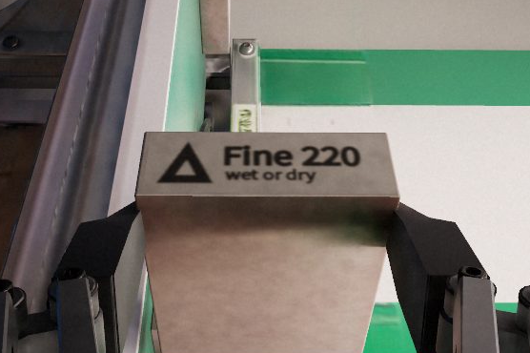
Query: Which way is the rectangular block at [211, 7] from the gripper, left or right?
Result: left
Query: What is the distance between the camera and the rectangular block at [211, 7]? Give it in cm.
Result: 57.3 cm
